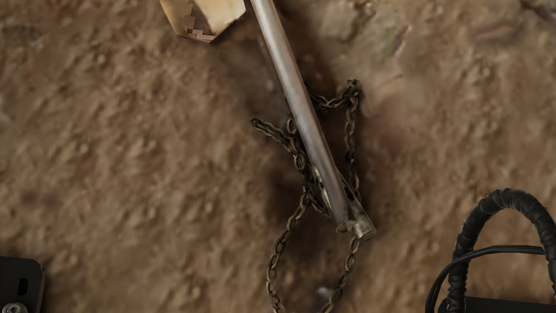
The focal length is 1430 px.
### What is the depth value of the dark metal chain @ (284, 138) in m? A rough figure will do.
around 0.85 metres

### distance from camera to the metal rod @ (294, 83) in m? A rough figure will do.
around 0.85 metres

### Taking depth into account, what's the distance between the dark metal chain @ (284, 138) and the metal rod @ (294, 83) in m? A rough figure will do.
around 0.03 metres

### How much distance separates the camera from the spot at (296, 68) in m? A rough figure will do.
around 0.86 metres

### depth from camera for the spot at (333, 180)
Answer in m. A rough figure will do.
around 0.82 metres

